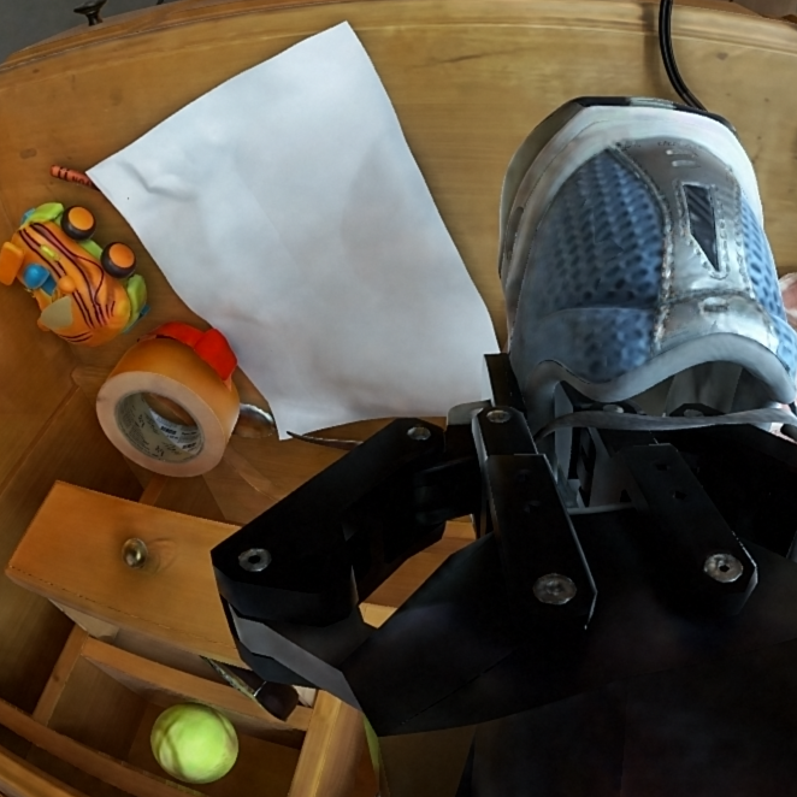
For the TCP to aim directly at the tennis ball at (202, 738), the required in-plane correction is 6.7 inches to the left and 11.7 inches down.
The forward offset of the tape roll at (210, 437) from the gripper's fingertips along the approach axis is 9.1 inches.
Before approaching the white paper at (259, 163), the arm must first move 5.1 inches to the left and 2.1 inches up.
Ignoring sideways offset, the white paper at (259, 163) is ahead of the fingertips along the gripper's axis by 7.7 inches.
